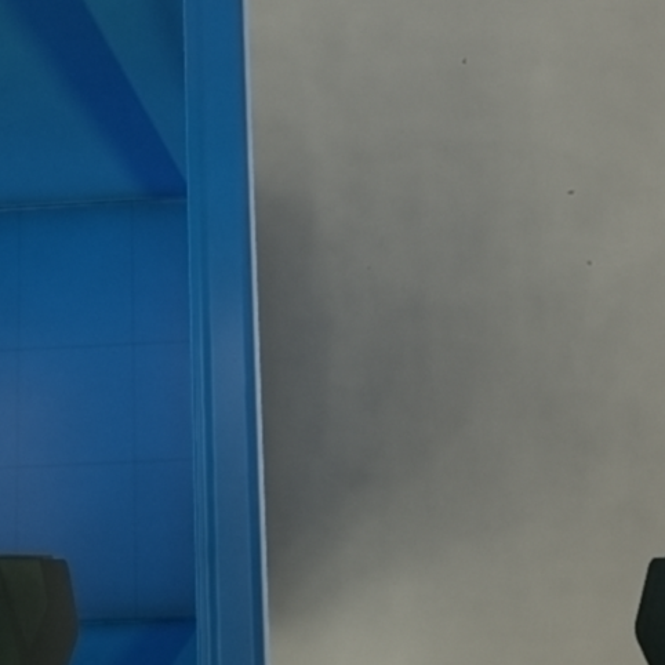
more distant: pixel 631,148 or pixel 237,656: pixel 631,148
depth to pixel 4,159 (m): 0.202
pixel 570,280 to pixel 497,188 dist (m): 0.038
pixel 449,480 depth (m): 0.242
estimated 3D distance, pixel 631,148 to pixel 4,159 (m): 0.190
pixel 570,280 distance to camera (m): 0.250
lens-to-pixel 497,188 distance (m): 0.257
